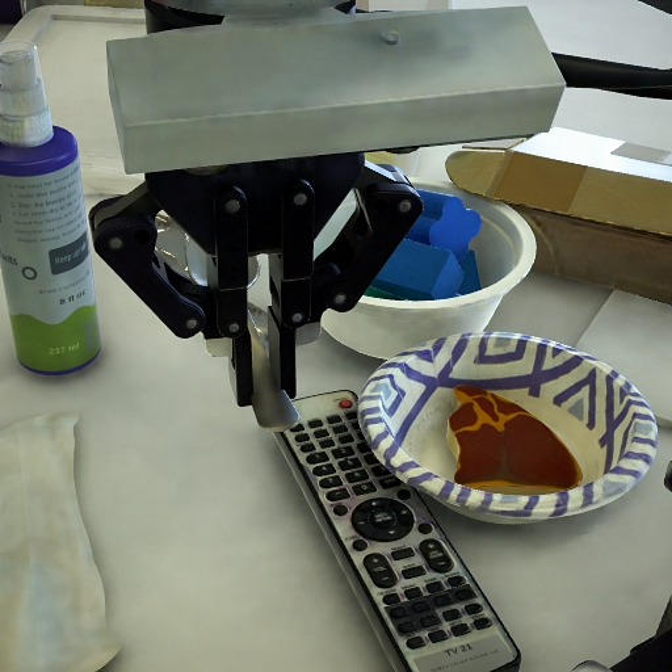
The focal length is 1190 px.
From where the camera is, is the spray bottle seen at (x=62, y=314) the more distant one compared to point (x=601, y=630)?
Yep
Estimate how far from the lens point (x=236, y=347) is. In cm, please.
48.8
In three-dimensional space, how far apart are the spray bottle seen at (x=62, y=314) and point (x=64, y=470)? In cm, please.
9.6
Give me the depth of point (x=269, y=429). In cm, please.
48.1
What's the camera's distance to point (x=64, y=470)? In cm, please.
61.8
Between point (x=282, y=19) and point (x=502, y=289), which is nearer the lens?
point (x=282, y=19)
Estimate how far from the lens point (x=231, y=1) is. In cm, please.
37.6
